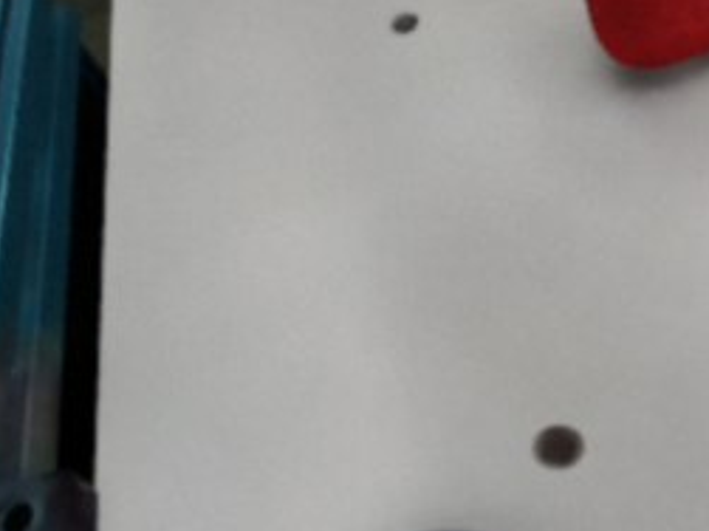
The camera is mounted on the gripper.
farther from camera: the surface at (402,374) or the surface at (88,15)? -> the surface at (88,15)
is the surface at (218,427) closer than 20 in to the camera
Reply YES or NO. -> YES
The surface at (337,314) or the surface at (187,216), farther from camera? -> the surface at (187,216)
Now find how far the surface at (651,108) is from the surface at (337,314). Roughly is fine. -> about 8 in
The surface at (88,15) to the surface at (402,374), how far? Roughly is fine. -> about 73 in
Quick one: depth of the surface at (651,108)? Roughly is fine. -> about 12 in
